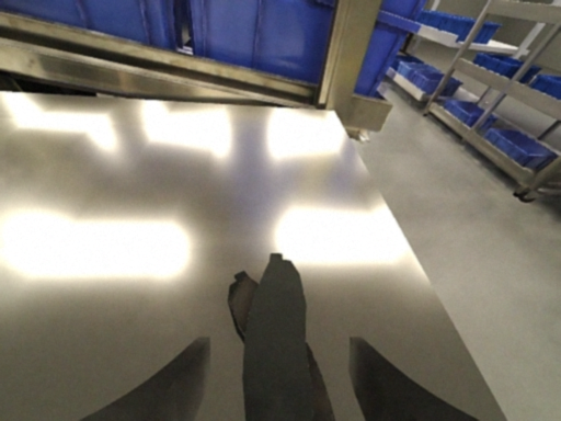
Q: Along the approach direction, how far is the spot at pixel x=286, y=354 past the fingertips? Reply in plain English.
A: The spot at pixel x=286, y=354 is 9 mm ahead.
Q: is it lined up with the spot at pixel x=249, y=295 within 50 mm or not
A: yes
Q: Compute the x-y correction (end-effector frame, no approach) needed to point the gripper at the spot at pixel x=239, y=297. Reply in plain English.
A: 30 mm left and 8 mm up.
Q: What distance along the pointing axis separates the jaws from the spot at pixel x=249, y=295? Reply in plain English.
A: About 44 mm, forward only.
Q: How far is the spot at pixel x=239, y=297 from where the picture was taken? Reply in plain English.
A: Maybe 151 mm.
Q: How far must I translate sideways so my jaws align with the spot at pixel x=286, y=354? Reply in plain English.
A: Probably 4 mm right.
